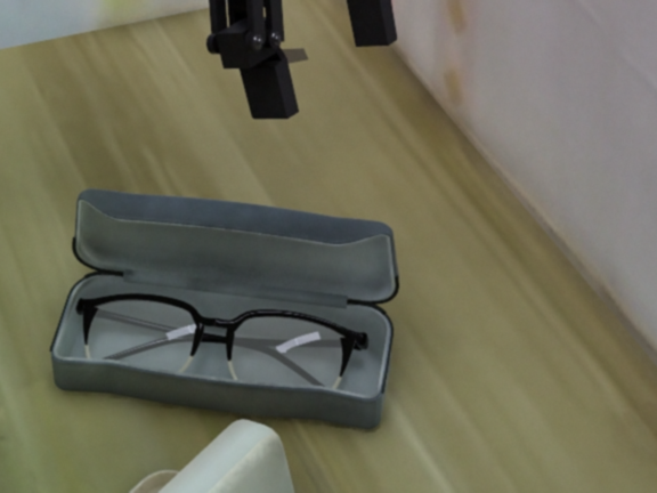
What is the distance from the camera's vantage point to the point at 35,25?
1049 millimetres

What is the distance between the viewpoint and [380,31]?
1.935 ft

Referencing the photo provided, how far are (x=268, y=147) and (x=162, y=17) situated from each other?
0.537ft

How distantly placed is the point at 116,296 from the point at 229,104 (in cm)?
22.2

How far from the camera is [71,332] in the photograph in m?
0.773

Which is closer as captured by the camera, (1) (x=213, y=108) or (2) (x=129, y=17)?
(1) (x=213, y=108)

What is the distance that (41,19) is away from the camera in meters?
1.044

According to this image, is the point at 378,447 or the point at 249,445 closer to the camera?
the point at 249,445

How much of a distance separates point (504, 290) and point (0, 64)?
1.202ft

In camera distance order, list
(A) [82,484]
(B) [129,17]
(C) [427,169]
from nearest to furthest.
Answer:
1. (A) [82,484]
2. (C) [427,169]
3. (B) [129,17]

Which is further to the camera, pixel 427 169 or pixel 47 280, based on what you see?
pixel 427 169

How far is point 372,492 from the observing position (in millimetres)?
715

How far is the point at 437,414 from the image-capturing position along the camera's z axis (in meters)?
0.755

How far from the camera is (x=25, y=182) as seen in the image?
0.892 m

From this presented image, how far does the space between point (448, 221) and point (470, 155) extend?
0.066m

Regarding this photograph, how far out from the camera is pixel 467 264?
0.844m

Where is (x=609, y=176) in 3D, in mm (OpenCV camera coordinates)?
(146, -36, 812)

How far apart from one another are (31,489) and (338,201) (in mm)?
261

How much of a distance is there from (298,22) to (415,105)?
0.121m

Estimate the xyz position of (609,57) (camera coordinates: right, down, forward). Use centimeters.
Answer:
(14.0, -9.4, 77.7)

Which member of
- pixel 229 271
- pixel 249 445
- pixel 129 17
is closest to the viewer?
pixel 249 445

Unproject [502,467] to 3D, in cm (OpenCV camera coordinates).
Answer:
(8.1, 10.3, 72.9)

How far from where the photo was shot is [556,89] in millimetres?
844
